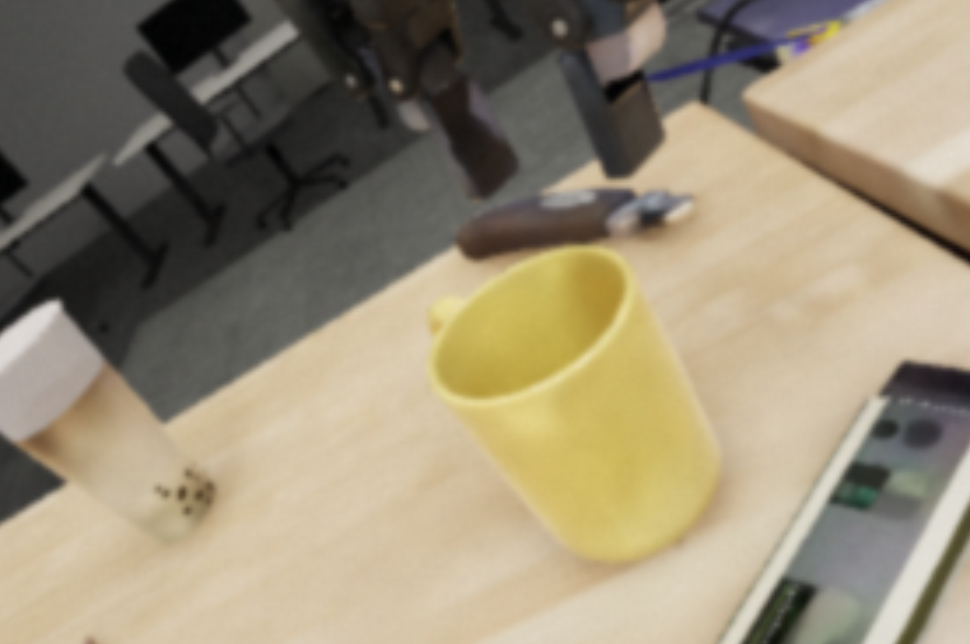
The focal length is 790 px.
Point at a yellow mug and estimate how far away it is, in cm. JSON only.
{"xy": [579, 400], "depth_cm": 26.5}
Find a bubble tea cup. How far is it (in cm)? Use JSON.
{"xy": [78, 432], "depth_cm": 46.9}
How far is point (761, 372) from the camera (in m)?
0.351
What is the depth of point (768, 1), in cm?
84.7
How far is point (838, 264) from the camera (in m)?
0.374
